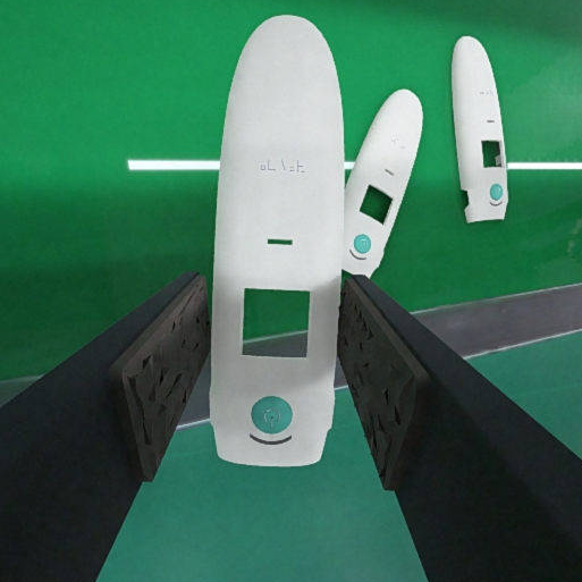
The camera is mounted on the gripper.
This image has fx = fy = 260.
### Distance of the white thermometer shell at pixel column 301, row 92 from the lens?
~3.0 inches

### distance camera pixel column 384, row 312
~2.2 inches

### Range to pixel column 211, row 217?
~5.9 inches

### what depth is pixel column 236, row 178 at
~3.0 inches

